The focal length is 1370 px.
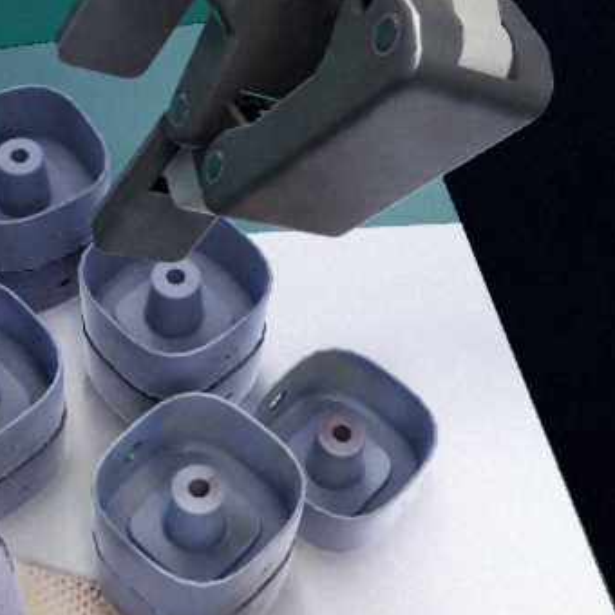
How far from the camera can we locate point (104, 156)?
0.677 metres

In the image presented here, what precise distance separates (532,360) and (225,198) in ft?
4.704

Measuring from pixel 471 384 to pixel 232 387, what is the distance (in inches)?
5.20

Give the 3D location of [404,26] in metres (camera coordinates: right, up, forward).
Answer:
(0.014, 0.039, 0.190)

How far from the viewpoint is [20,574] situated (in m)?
0.639

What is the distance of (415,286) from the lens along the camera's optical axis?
75.5cm

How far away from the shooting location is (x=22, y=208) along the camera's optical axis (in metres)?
0.684

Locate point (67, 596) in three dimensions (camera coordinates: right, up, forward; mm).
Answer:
(-111, -134, 636)

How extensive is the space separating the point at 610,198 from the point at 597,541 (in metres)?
0.477

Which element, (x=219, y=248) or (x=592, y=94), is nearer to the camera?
(x=219, y=248)

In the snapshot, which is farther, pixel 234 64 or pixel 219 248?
pixel 219 248

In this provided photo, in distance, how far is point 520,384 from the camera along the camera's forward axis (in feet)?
2.390

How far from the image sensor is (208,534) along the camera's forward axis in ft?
1.944

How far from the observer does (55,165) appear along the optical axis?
710mm

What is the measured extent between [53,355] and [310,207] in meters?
0.412

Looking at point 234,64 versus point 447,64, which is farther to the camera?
point 234,64

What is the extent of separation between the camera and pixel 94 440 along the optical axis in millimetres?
684

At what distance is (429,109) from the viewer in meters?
0.198

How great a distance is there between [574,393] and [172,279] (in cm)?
103.7

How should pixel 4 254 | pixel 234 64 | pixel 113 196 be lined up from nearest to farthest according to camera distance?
pixel 234 64 → pixel 113 196 → pixel 4 254

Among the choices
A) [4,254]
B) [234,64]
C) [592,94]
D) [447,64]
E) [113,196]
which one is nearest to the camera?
[447,64]

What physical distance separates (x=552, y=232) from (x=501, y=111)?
5.123 feet

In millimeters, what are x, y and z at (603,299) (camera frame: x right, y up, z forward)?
(359, 11, 1688)
